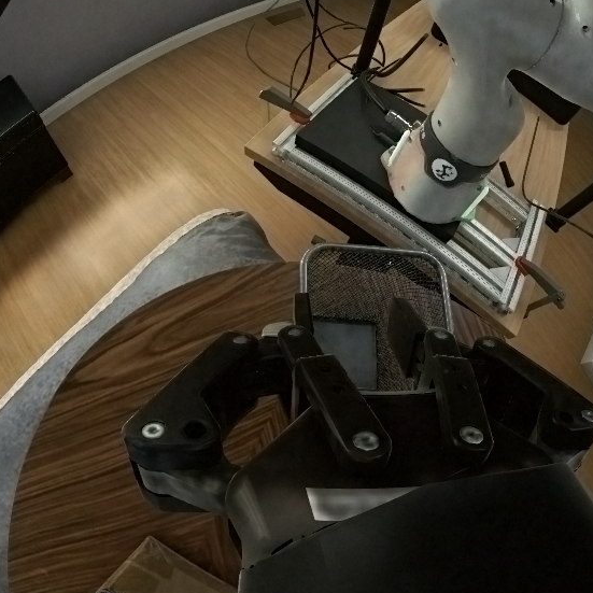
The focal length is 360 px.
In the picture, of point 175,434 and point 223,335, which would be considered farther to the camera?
point 223,335

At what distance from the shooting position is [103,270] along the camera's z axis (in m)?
1.260

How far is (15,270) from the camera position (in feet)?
3.940

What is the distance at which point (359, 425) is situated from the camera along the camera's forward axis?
0.251ft

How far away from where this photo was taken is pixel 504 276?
1.874ft

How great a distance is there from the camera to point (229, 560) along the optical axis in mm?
246

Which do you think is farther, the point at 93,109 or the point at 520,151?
the point at 93,109

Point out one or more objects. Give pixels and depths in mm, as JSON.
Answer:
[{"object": "grey mesh penholder", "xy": [350, 351], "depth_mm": 315}]

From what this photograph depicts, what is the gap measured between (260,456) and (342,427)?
0.019 m

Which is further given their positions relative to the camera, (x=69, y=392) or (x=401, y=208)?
(x=401, y=208)

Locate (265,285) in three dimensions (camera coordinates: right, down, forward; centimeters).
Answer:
(-2.8, -1.0, 32.7)

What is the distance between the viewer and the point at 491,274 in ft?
1.848

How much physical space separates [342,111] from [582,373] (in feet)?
5.754

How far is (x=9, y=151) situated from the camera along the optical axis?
987 mm

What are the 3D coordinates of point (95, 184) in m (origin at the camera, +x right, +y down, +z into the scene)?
(-0.865, -0.490, 1.361)

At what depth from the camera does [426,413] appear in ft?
0.295

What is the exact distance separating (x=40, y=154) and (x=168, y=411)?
60.95 inches

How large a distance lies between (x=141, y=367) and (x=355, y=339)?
18.9cm
